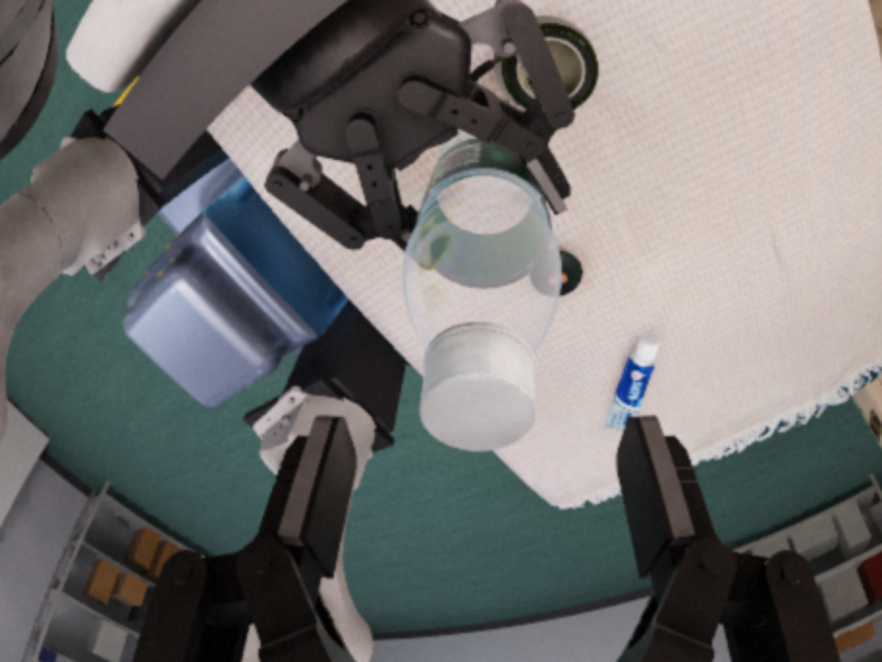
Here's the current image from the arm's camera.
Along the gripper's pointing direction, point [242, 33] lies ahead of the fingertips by 0.03 metres.
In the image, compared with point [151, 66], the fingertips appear lower.
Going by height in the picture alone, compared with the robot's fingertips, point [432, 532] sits lower.
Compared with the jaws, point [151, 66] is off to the left.
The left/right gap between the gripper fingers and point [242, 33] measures 0.06 metres left.
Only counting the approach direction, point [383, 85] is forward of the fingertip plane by 0.11 metres.
